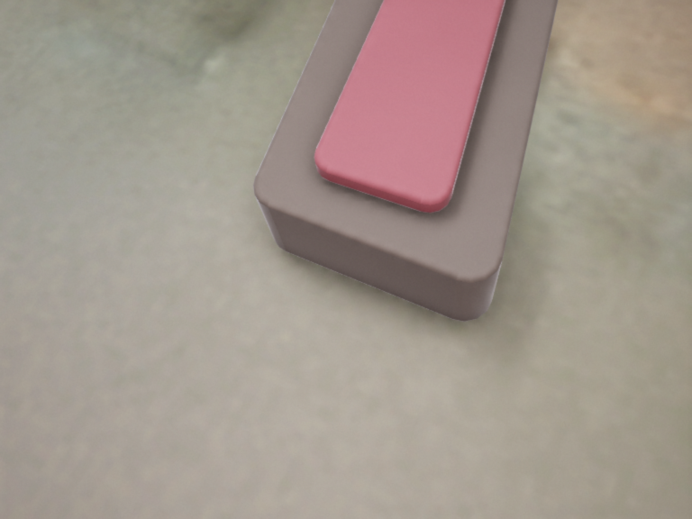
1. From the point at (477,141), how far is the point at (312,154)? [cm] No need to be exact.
~8 centimeters.
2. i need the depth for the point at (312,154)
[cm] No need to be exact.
~30 centimeters.
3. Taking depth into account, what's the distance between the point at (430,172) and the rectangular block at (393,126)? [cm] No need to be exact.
~3 centimeters.
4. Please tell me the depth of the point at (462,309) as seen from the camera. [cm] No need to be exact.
~29 centimeters.
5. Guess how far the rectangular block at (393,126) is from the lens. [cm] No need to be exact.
~28 centimeters.
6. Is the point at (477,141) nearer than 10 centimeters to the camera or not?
No.
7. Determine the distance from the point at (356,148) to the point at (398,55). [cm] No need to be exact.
~6 centimeters.
